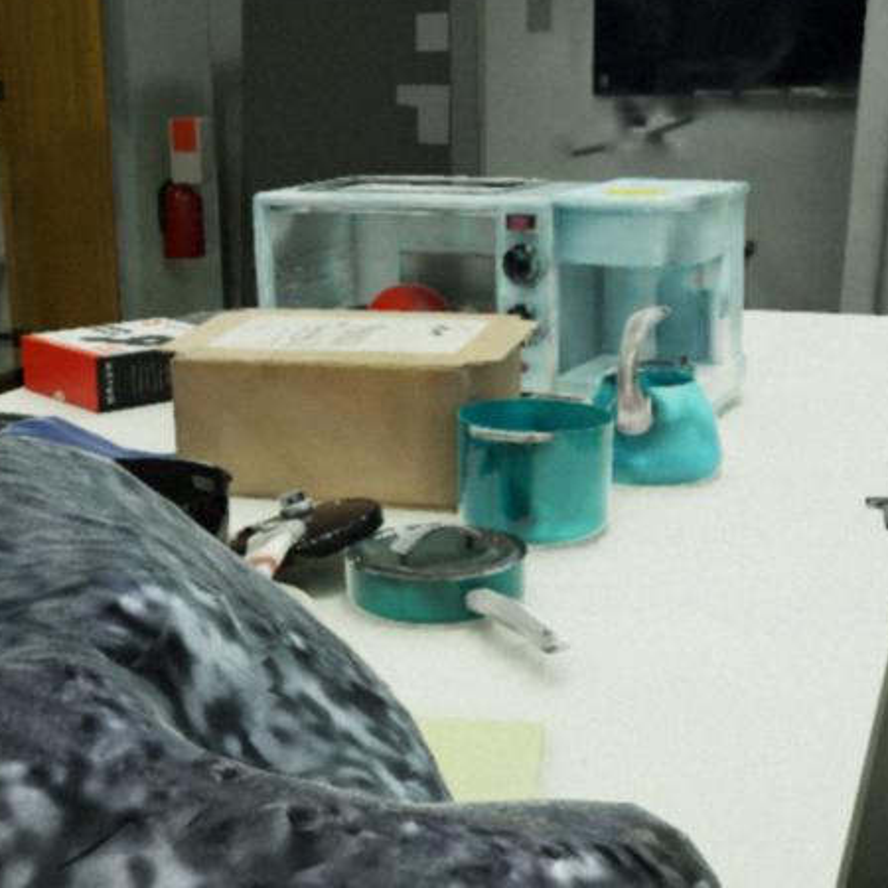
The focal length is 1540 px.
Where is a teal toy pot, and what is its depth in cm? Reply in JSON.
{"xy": [514, 474], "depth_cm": 103.6}
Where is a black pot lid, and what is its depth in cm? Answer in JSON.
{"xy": [308, 543], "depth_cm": 94.6}
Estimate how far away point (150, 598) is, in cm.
47.1
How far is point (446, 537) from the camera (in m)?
0.985
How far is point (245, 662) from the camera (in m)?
0.494
